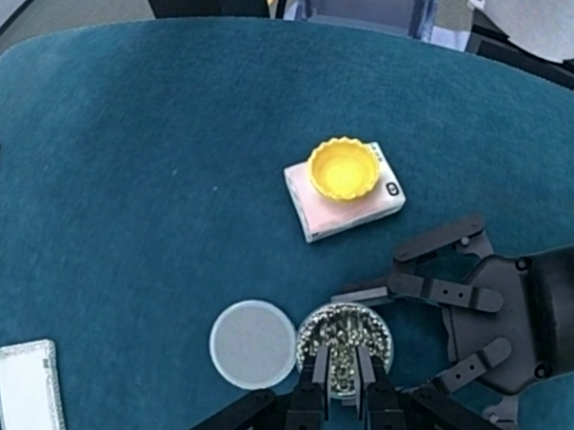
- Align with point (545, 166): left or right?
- I'd say right.
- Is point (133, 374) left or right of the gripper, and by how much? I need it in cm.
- 15.6 cm left or so.
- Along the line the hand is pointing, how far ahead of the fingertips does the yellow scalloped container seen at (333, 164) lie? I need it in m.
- That'd be 0.092 m.
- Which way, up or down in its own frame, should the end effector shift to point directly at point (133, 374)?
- The gripper should go down.
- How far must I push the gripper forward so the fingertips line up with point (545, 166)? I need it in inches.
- Around 5.2 in forward.
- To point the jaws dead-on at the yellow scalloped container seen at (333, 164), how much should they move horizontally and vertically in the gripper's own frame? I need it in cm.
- Go 0.6 cm left and 10.6 cm up.
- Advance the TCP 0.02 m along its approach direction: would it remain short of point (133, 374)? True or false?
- true
